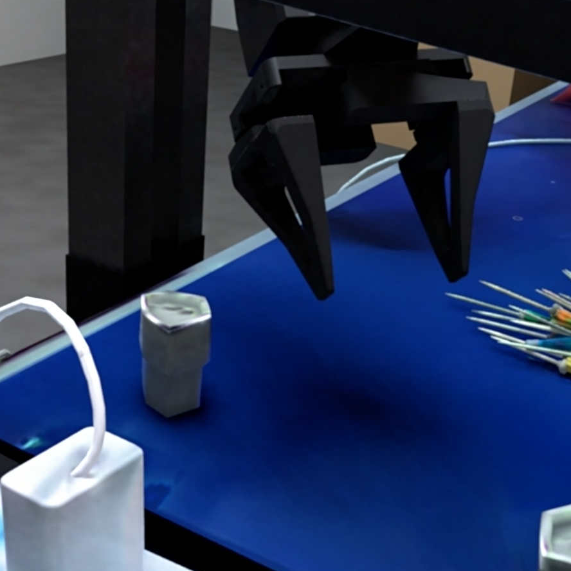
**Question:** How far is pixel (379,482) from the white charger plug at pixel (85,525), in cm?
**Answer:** 20.3

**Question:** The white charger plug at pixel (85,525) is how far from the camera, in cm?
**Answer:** 33.1

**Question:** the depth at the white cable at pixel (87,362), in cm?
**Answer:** 33.0

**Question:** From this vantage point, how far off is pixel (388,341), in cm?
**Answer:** 63.8

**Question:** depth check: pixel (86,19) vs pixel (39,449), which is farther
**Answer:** pixel (86,19)

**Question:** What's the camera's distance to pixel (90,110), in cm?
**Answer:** 102.2

